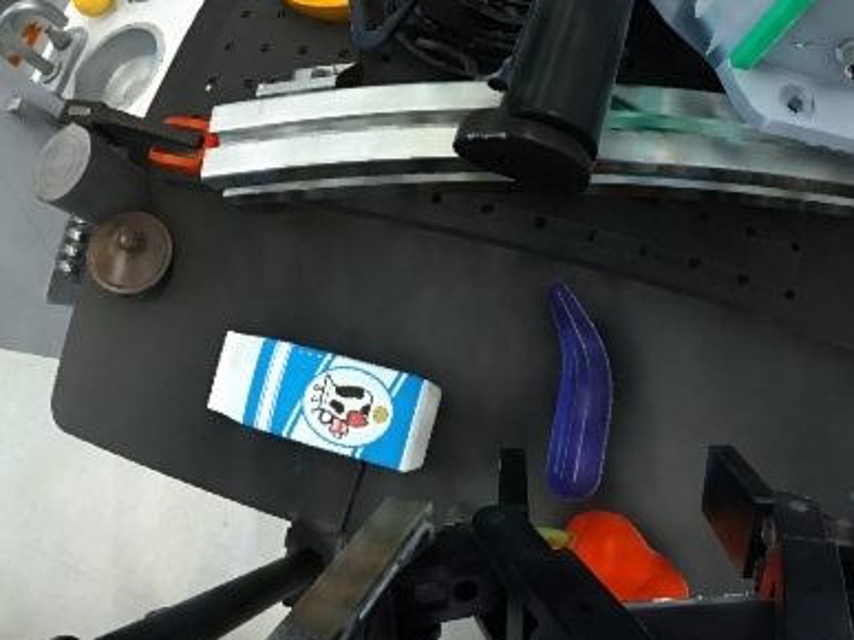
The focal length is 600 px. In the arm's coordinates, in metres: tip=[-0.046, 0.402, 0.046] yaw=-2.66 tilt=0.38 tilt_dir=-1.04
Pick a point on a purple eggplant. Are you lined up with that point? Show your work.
Purple eggplant: at (585, 457)
Where the gripper would land: (587, 460)
Error right in the picture ~ 0.000 m
Error up in the picture ~ 0.001 m
Picture right, in the arm's axes = (cos(yaw), sin(yaw)) = (cos(-2.66), sin(-2.66)) = (-0.886, -0.463)
Picture up, in the arm's axes = (-sin(yaw), cos(yaw)) = (0.463, -0.886)
Move = error right * picture right + error up * picture up = 0.000 * (-0.886, -0.463) + 0.001 * (0.463, -0.886) = (0.000, -0.001) m
Goal = tip + move = (-0.046, 0.402) + (0.000, -0.001) = (-0.046, 0.401) m
Distance to move = sqrt(0.000**2 + (-0.001)**2) = 0.001 m
Lined up (within 0.02 m)? 0.001 < 0.02, so yes
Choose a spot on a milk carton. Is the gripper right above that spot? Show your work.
Milk carton: at (272, 391)
Where the gripper would land: (587, 460)
Error right in the picture ~ -0.132 m
Error up in the picture ~ 0.030 m
Picture right, in the arm's axes = (cos(yaw), sin(yaw)) = (cos(-2.66), sin(-2.66)) = (-0.886, -0.463)
Picture up, in the arm's axes = (-sin(yaw), cos(yaw)) = (0.463, -0.886)
Move = error right * picture right + error up * picture up = -0.132 * (-0.886, -0.463) + 0.030 * (0.463, -0.886) = (0.131, 0.035) m
Goal = tip + move = (-0.046, 0.402) + (0.131, 0.035) = (0.085, 0.437) m
Distance to move = sqrt(0.131**2 + 0.035**2) = 0.136 m
Lined up (within 0.02 m)? 0.136 >= 0.02, so no
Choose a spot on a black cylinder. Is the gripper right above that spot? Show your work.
Black cylinder: at (539, 82)
Where the gripper would land: (587, 460)
Error right in the picture ~ -0.019 m
Error up in the picture ~ 0.134 m
Picture right, in the arm's axes = (cos(yaw), sin(yaw)) = (cos(-2.66), sin(-2.66)) = (-0.886, -0.463)
Picture up, in the arm's axes = (-sin(yaw), cos(yaw)) = (0.463, -0.886)
Move = error right * picture right + error up * picture up = -0.019 * (-0.886, -0.463) + 0.134 * (0.463, -0.886) = (0.079, -0.110) m
Goal = tip + move = (-0.046, 0.402) + (0.079, -0.110) = (0.033, 0.292) m
Distance to move = sqrt(0.079**2 + (-0.110)**2) = 0.135 m
Lined up (within 0.02 m)? 0.135 >= 0.02, so no
